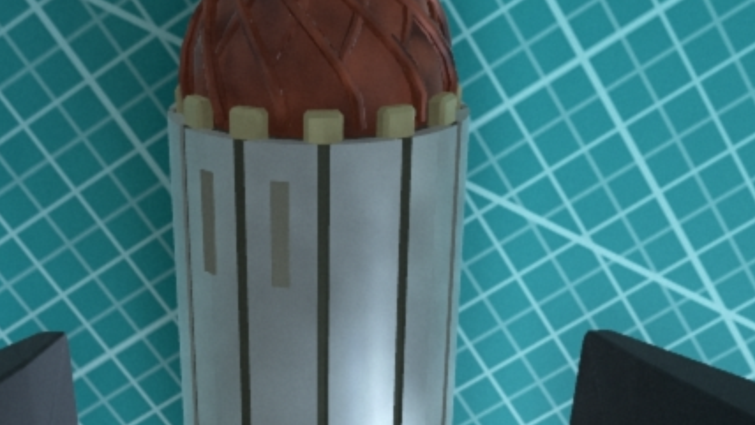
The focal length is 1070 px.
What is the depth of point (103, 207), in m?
0.132
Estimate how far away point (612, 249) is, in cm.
13.5
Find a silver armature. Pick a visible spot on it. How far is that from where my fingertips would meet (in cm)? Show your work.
Where the fingertips would meet: pixel (325, 383), depth ≈ 11.4 cm
Silver armature: pixel (325, 138), depth ≈ 9.9 cm
Forward = object depth - fingertip depth = 9.9 - 11.4 = -1.5 cm
Right of the fingertips ≈ -0.1 cm
Down from the fingertips ≈ -2.4 cm
Total distance = √(forward² + right² + down²) = √((-1.5)² + (-0.1)² + (-2.4)²) = 2.8 cm
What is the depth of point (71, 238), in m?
0.134
